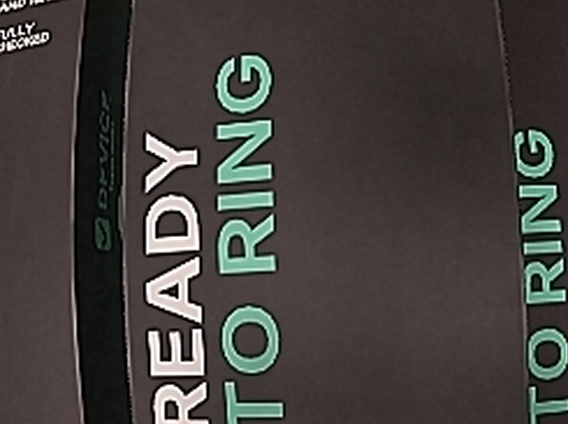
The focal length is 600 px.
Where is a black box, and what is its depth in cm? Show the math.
Pixel: (348, 177)
Opposite edges: (123, 217), (519, 198)
Size in pixels = √((519 - 123)² + (217 - 198)²) = 396 px
True size ≈ 10.4 cm
Distance = focal length · true size / size in pixels = 600 · 10.4 / 396 = 15.8 cm
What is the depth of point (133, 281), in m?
0.151
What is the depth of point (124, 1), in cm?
18.2
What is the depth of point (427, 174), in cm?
14.5
